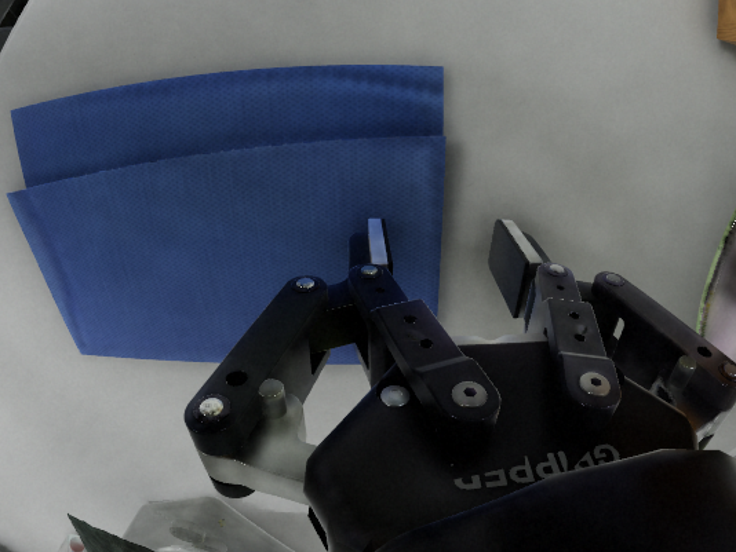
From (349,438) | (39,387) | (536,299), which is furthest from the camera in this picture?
(39,387)

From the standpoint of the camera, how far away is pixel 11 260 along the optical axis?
184 mm

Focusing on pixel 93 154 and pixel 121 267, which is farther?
pixel 121 267

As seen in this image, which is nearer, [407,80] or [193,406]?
[193,406]

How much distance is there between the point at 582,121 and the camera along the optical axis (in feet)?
0.498

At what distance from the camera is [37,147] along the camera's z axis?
0.498ft

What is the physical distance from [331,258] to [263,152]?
0.051 m

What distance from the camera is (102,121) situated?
14.8 centimetres

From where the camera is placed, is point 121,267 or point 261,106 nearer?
point 261,106

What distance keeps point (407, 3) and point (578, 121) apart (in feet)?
0.263

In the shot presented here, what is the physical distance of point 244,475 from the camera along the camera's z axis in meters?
0.079

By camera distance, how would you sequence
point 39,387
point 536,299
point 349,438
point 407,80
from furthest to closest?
point 39,387 → point 407,80 → point 536,299 → point 349,438

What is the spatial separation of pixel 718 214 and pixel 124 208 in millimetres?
282

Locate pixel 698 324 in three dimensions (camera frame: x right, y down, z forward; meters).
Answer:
(0.191, 0.029, 0.202)

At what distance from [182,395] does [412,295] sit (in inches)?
5.72

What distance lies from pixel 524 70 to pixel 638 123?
57 mm

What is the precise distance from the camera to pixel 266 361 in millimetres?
91

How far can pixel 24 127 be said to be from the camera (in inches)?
5.76

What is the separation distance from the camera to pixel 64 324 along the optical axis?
20.5 centimetres

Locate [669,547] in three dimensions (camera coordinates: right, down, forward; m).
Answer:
(0.029, 0.027, 0.030)

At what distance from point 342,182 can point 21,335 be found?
224mm

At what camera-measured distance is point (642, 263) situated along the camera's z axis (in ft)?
0.606

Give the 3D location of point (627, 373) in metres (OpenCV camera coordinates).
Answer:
(0.076, 0.029, 0.111)
